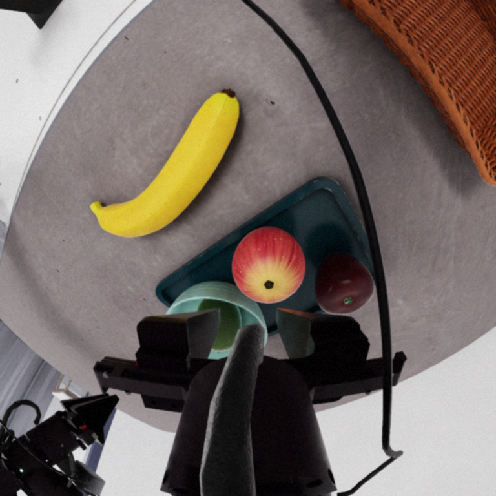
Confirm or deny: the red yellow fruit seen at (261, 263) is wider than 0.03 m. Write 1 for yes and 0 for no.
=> 1
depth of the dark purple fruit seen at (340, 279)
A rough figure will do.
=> about 0.22 m
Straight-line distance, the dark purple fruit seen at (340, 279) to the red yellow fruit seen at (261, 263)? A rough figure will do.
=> about 0.08 m
